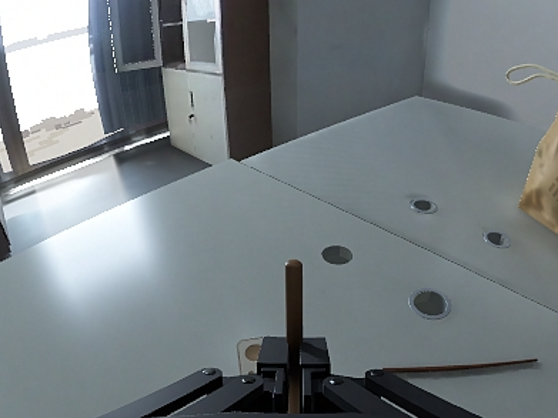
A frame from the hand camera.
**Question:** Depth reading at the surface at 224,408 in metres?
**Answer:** 0.067

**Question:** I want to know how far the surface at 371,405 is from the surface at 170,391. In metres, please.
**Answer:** 0.043

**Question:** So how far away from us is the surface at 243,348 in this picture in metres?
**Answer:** 0.319

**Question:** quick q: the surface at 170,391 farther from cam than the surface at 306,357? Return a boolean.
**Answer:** false

